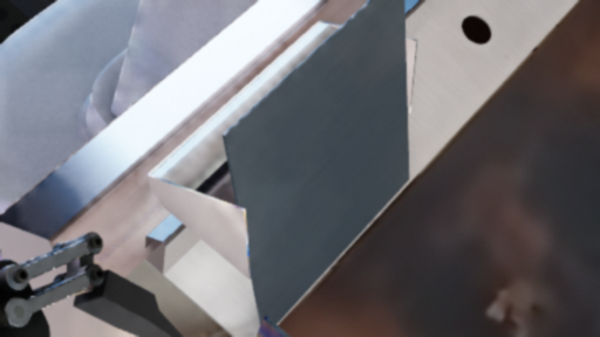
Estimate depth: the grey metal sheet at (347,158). 0.573 m
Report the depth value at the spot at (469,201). 0.646 m
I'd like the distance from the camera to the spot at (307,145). 0.534 m
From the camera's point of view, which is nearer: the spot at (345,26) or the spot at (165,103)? the spot at (345,26)
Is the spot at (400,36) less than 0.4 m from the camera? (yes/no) no
